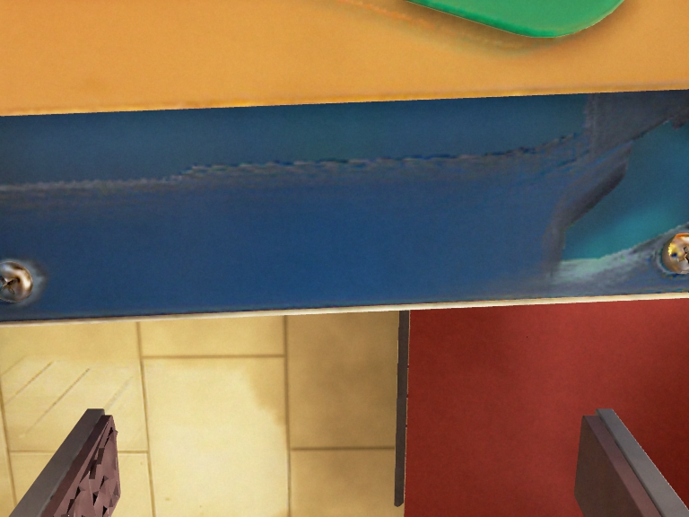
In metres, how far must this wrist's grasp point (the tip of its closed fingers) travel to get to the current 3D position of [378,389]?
1.01

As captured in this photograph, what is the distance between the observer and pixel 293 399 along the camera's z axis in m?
1.16

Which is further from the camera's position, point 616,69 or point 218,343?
point 218,343

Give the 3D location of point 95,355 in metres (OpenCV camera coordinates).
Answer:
(-0.365, 0.143, 1.133)

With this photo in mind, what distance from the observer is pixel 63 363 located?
1136 mm

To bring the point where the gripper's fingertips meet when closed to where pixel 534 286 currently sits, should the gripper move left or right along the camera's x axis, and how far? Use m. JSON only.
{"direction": "right", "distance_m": 0.029}

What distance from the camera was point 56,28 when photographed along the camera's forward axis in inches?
3.39

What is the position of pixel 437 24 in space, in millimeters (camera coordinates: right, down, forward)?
(10, -26, 86)

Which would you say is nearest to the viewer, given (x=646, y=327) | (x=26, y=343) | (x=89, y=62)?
(x=89, y=62)

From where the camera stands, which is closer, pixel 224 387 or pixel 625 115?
pixel 625 115

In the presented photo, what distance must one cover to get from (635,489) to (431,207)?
6.1cm

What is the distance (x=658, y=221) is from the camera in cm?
12.1

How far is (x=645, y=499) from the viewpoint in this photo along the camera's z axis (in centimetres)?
12.9

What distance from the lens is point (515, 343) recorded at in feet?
2.80

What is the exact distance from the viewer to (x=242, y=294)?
124 mm

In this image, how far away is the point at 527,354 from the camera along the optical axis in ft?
2.81

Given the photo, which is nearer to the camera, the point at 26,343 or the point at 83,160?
the point at 83,160

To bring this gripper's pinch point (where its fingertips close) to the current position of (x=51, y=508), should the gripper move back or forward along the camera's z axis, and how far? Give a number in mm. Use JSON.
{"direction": "back", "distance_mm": 33}

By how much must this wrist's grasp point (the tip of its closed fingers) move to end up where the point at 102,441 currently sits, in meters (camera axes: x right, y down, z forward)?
(-0.048, -0.005, -0.009)

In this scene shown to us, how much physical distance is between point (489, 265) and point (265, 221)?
0.118ft

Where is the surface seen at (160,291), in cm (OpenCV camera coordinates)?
(-2.9, 0.5, 12.3)

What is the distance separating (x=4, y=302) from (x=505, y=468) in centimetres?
84.7

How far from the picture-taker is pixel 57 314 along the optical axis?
0.12 metres

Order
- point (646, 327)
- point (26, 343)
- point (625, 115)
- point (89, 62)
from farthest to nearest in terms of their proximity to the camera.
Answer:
point (26, 343) > point (646, 327) > point (625, 115) > point (89, 62)

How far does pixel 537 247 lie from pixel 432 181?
0.02 m

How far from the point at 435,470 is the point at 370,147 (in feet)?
2.73

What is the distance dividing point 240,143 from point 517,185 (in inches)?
1.68
